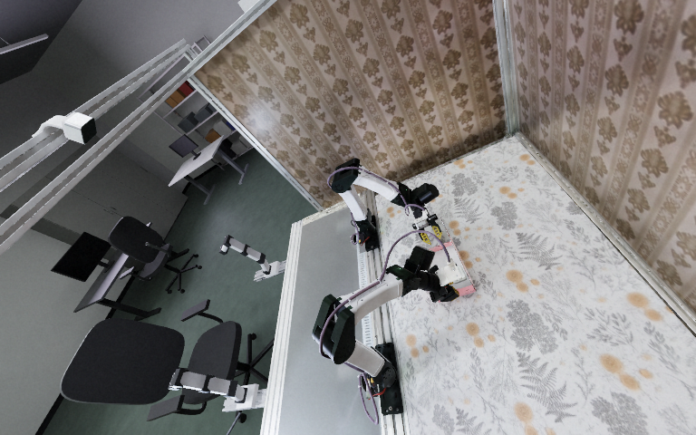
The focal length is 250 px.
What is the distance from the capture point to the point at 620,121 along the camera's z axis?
0.590 metres

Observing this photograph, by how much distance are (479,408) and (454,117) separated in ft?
3.583

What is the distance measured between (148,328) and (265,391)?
48.65 inches

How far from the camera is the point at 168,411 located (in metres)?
1.380

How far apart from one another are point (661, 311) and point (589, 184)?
0.388m

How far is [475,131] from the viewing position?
1.208 meters

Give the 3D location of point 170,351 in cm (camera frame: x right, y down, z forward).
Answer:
(-124.5, 93.9, 176.6)

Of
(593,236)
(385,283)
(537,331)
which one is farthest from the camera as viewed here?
(593,236)

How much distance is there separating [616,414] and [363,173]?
885mm

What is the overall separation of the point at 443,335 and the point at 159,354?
1.900m

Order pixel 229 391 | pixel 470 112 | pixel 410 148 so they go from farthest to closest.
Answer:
pixel 410 148
pixel 470 112
pixel 229 391

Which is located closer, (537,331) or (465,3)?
(537,331)

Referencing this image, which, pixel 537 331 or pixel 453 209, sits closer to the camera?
pixel 537 331

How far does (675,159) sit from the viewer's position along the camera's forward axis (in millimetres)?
496

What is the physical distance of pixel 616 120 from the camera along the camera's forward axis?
0.598 meters

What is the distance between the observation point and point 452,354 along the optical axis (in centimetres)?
78.3

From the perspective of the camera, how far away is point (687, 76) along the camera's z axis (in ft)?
1.362

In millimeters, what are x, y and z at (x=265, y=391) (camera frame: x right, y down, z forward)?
(-346, 724, 1049)

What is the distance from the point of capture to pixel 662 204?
0.567 m

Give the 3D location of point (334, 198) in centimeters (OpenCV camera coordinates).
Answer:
(-7.9, -11.7, 150.8)

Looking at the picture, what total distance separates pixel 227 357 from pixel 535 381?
1724 millimetres

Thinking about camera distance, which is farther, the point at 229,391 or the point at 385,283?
the point at 229,391

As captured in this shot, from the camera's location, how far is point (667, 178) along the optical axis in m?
0.530
